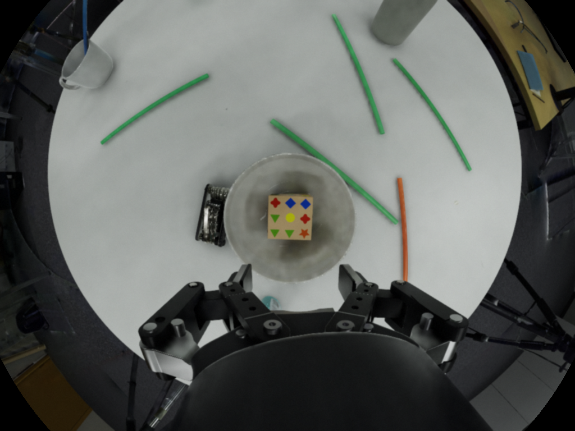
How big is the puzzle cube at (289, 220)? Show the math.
True size ≈ 5.6 cm
Edge pixels: (289, 239), (290, 193)
Size in pixels = √((290 - 289)² + (239 - 193)²) = 46 px
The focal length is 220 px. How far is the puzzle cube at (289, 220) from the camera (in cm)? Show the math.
Distance from the camera = focal length × true size / size in pixels = 220 × 5.6 / 46 = 26.8 cm
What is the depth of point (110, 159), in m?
0.315
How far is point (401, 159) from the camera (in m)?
0.318
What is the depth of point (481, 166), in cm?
31.7
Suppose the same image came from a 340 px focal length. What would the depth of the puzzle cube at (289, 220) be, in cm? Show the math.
Distance from the camera = focal length × true size / size in pixels = 340 × 5.6 / 46 = 41.4 cm
